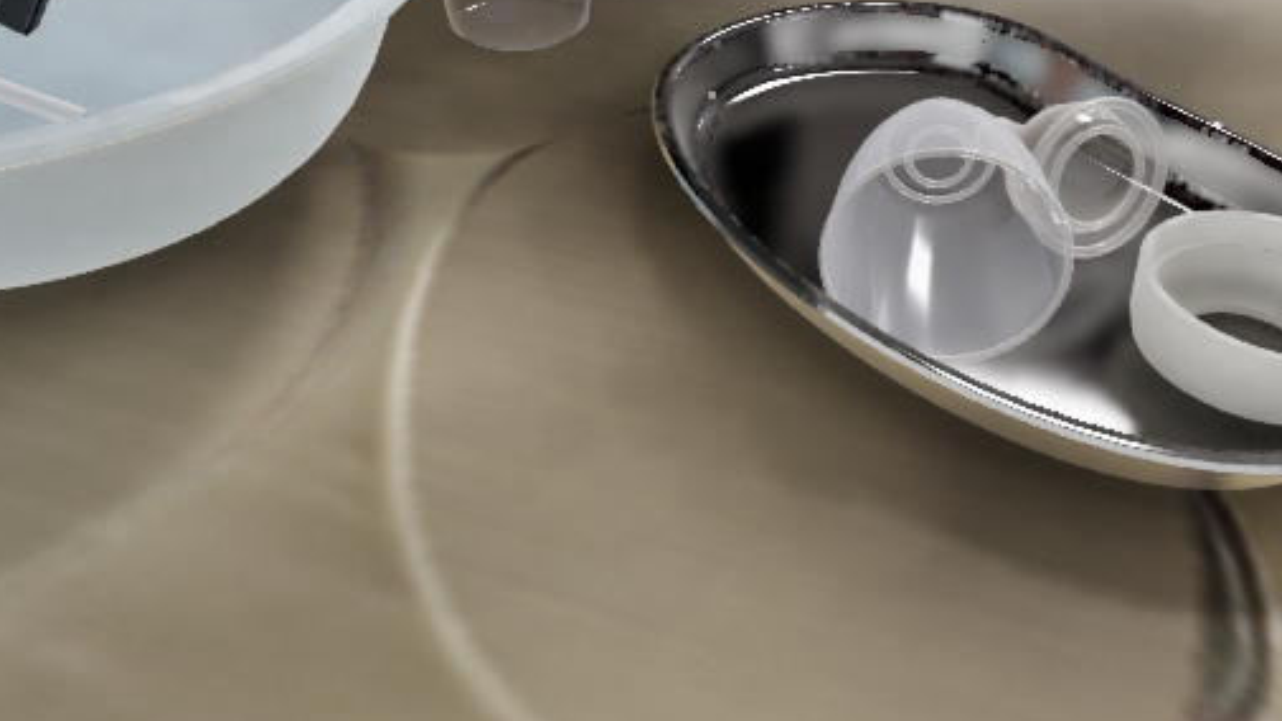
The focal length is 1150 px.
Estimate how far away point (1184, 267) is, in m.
0.251
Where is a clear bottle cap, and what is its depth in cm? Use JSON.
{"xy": [963, 277], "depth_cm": 25.7}
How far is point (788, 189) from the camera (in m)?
0.291
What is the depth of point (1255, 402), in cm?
21.6
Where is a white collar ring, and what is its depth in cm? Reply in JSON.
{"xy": [1265, 257], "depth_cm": 24.8}
